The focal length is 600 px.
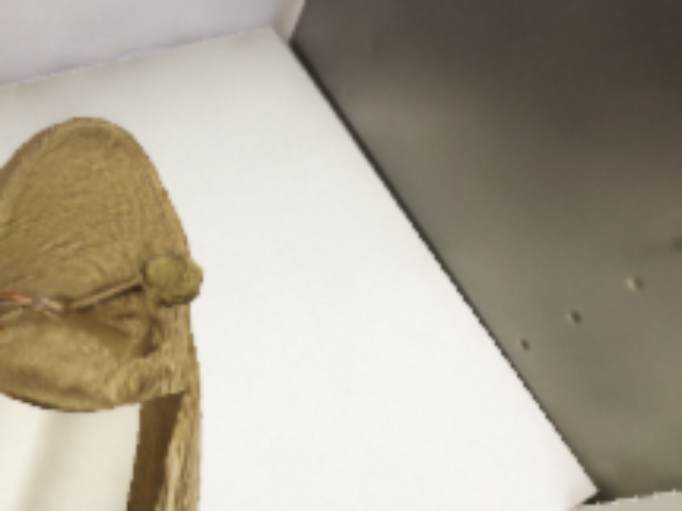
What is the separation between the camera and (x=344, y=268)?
0.31 m

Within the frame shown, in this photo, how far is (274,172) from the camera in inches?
12.64

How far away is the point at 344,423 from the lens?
0.26 meters

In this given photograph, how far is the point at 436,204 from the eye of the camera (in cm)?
32.0

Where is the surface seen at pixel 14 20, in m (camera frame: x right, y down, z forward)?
(-0.154, -0.107, 0.255)

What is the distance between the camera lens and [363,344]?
0.947ft

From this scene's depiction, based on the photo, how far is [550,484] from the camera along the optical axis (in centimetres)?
29.0

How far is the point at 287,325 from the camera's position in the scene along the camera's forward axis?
0.28m

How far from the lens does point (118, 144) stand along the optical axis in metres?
0.23

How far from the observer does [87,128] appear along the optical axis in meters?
0.23
